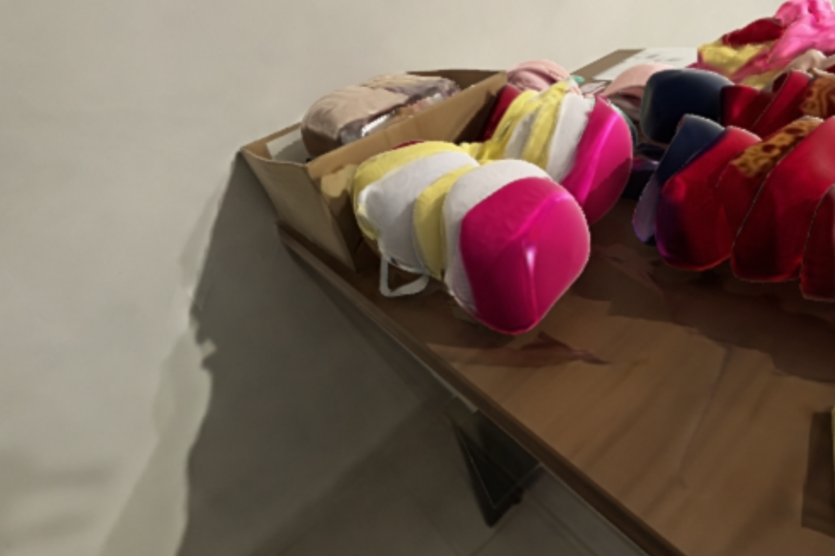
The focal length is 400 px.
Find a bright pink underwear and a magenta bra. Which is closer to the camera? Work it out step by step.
Bright pink underwear: pixel (805, 36), depth ≈ 46.5 cm
Magenta bra: pixel (538, 255), depth ≈ 31.0 cm
Depths: 31.0 < 46.5
Answer: magenta bra
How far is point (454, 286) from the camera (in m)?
0.345
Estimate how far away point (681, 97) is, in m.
0.428
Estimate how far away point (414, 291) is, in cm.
41.2
